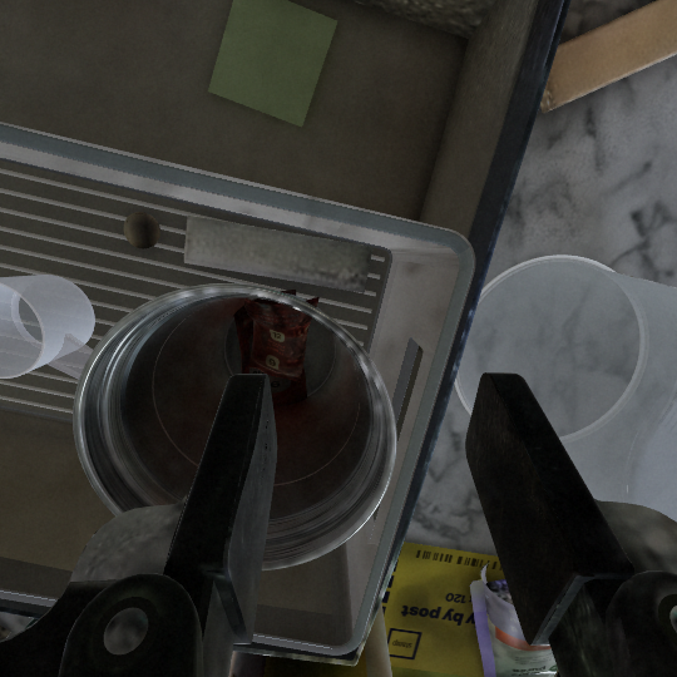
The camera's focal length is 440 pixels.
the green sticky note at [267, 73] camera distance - 22.5 centimeters
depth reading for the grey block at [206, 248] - 22.5 centimeters
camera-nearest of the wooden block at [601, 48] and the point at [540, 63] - the point at [540, 63]
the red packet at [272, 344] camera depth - 21.9 centimeters
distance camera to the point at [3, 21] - 22.0 centimeters
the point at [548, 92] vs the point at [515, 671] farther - the point at [515, 671]
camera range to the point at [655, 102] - 23.6 centimeters
